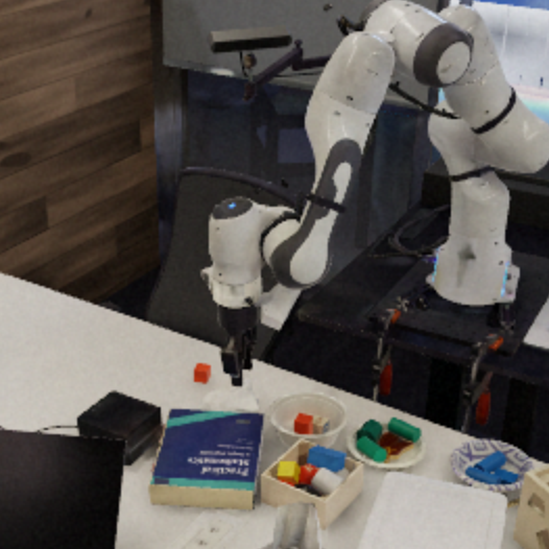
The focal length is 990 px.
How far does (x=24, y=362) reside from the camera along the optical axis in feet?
6.99

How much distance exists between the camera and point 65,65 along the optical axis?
3.47 meters

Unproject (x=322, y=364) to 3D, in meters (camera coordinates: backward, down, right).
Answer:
(-3.582, 0.327, 0.174)

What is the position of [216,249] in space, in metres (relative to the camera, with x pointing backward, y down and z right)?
(-1.682, -0.042, -0.099)

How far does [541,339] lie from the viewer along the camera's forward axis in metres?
1.96

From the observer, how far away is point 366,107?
1616 millimetres

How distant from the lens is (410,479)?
1602mm

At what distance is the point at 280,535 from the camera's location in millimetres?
1407

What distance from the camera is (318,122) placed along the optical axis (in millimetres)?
1626

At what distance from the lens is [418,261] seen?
225.8cm

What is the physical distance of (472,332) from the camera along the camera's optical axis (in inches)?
77.57

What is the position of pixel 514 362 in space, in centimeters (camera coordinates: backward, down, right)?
(-189.4, 16.9, 46.0)
